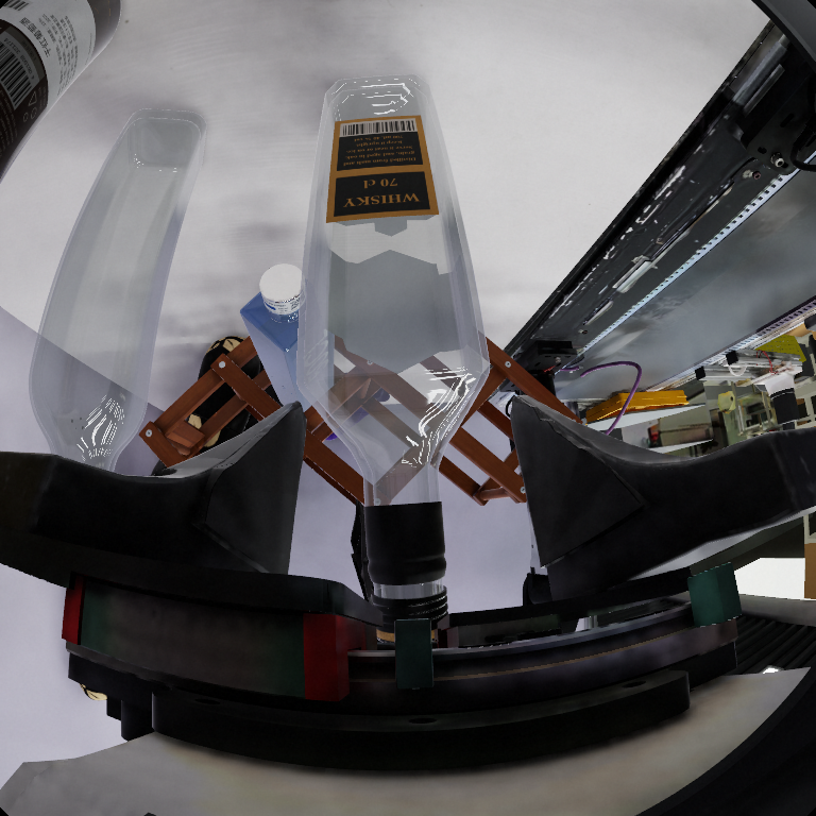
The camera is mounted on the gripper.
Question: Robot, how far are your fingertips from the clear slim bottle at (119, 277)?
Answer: Looks like 13.8 cm.

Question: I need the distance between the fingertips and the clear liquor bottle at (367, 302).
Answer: Estimated at 3.7 cm.

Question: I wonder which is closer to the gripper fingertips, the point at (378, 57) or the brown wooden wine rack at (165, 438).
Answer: Go with the point at (378, 57).

